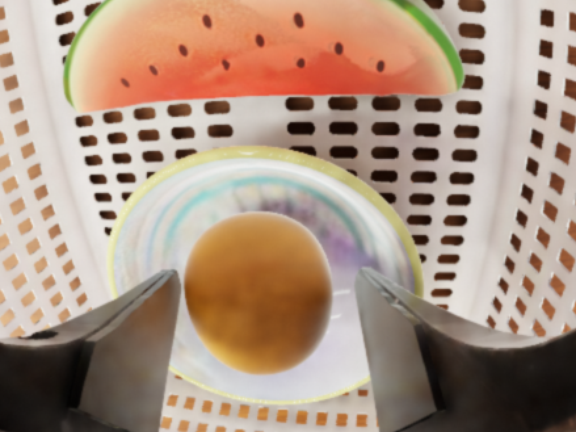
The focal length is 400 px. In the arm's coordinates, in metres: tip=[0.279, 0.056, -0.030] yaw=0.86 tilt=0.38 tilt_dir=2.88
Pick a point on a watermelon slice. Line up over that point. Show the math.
Watermelon slice: pixel (315, 13)
Spot straight below the gripper: (275, 232)
Error right in the image: about 0.016 m
Error up in the image: about 0.085 m
Image right, in the arm's axes = (cos(yaw), sin(yaw)) = (cos(0.86), sin(0.86)) = (0.652, 0.758)
Image up, in the arm's axes = (-sin(yaw), cos(yaw)) = (-0.758, 0.652)
Move = error right * image right + error up * image up = 0.016 * (0.652, 0.758) + 0.085 * (-0.758, 0.652) = (-0.054, 0.068) m
Goal = tip + move = (0.279, 0.056) + (-0.054, 0.068) = (0.225, 0.124) m
Distance to move = sqrt((-0.054)^2 + 0.068^2) = 0.087 m
Lined up before the move (within 0.02 m)? 0.087 >= 0.02, so no
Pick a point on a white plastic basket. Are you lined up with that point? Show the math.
White plastic basket: pixel (507, 145)
Spot straight below the gripper: (275, 232)
Error right in the image: about 0.090 m
Error up in the image: about 0.043 m
Image right, in the arm's axes = (cos(yaw), sin(yaw)) = (cos(0.86), sin(0.86)) = (0.652, 0.758)
Image up, in the arm's axes = (-sin(yaw), cos(yaw)) = (-0.758, 0.652)
Move = error right * image right + error up * image up = 0.090 * (0.652, 0.758) + 0.043 * (-0.758, 0.652) = (0.026, 0.096) m
Goal = tip + move = (0.279, 0.056) + (0.026, 0.096) = (0.305, 0.152) m
Distance to move = sqrt(0.026^2 + 0.096^2) = 0.099 m
Lined up (within 0.02 m)? 0.099 >= 0.02, so no
